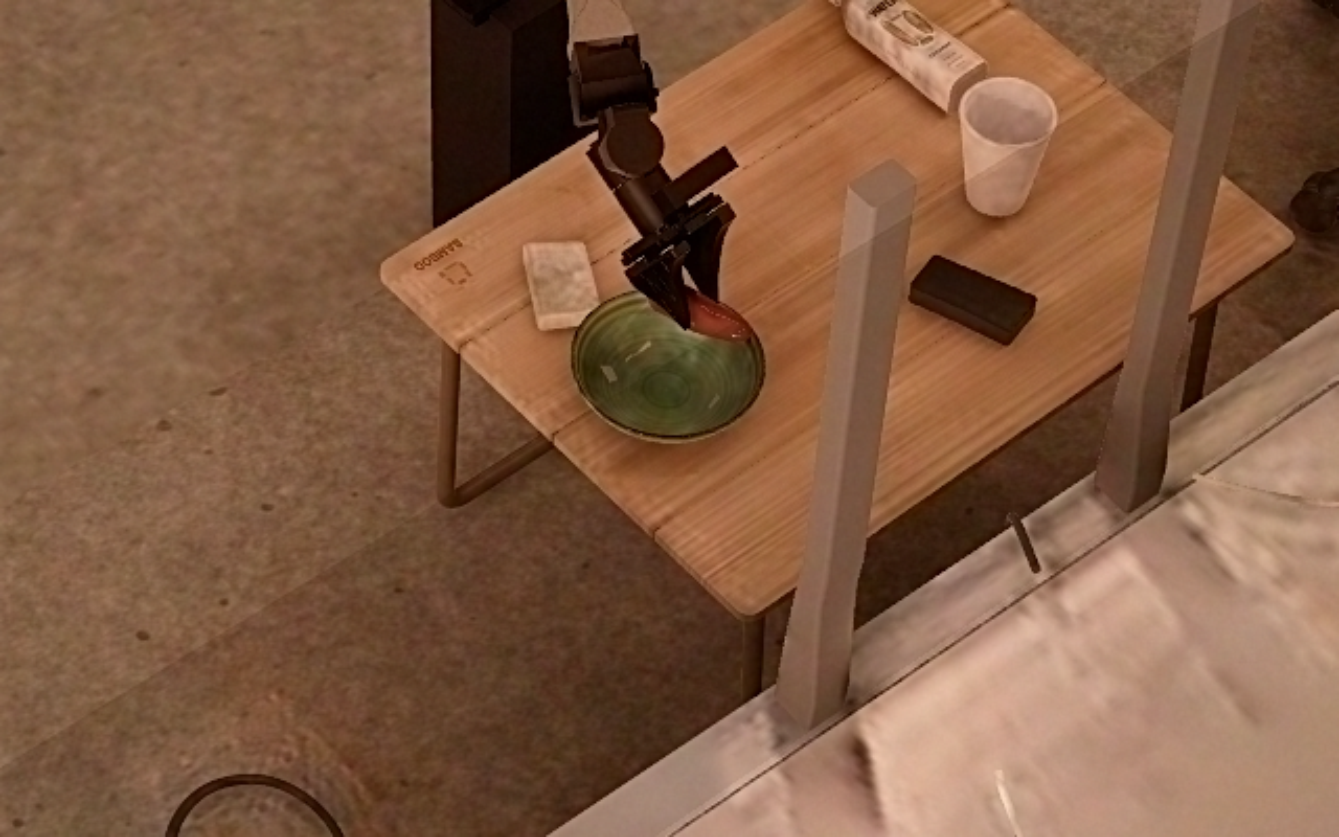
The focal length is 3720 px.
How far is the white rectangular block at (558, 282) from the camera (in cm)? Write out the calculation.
Real size ≈ 6.7 cm
Edge pixels: (529, 289), (591, 276)
Size in the image = sqrt((591 - 529)^2 + (289 - 276)^2) = 63 px
Depth = focal length * real size / size in the image = 3720 * 6.7 / 63 = 395.6 cm
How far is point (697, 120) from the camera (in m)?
4.075
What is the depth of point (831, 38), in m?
4.163
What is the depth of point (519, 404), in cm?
381.3
